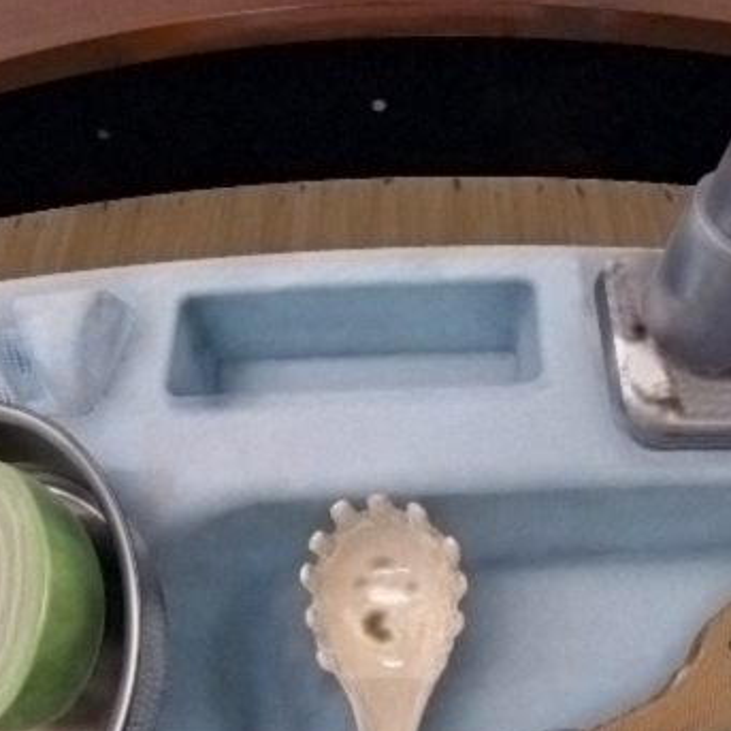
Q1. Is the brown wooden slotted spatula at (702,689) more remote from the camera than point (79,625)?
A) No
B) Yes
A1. B) Yes

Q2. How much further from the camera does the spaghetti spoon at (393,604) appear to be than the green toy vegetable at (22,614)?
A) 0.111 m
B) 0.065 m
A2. B) 0.065 m

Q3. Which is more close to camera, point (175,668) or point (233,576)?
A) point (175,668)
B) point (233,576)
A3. A) point (175,668)

